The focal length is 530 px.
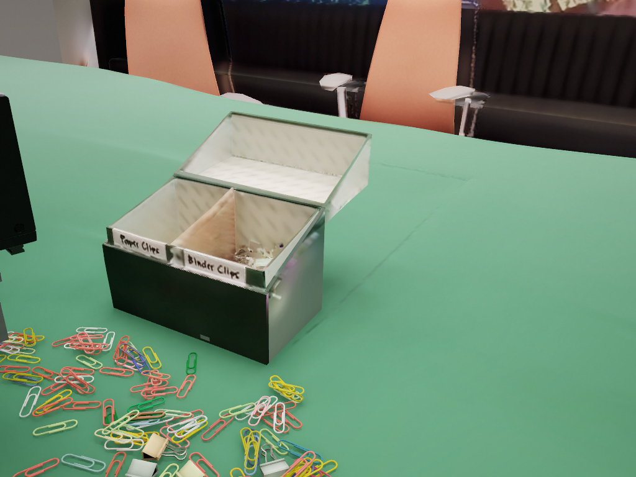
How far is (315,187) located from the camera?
1.784 ft

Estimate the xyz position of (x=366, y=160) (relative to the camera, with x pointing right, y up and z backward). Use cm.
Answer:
(4.9, 7.9, -53.9)

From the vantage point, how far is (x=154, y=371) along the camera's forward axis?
0.422 m

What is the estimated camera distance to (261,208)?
504 millimetres

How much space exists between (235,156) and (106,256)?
0.197 m

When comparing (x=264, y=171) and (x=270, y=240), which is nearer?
(x=270, y=240)

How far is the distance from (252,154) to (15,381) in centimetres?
32.6

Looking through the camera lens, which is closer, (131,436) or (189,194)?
(131,436)

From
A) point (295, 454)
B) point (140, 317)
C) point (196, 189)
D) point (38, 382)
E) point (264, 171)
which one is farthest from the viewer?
point (264, 171)

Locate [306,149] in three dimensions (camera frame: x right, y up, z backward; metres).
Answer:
(-0.012, 0.097, -0.574)

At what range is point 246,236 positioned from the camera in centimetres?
52.5

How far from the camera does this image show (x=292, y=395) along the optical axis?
39.9cm

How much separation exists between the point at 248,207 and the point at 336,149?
0.386 ft

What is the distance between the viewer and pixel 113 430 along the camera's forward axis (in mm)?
362

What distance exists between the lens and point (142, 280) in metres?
0.477

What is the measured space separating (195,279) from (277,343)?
88mm

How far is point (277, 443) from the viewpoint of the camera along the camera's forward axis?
1.182 feet
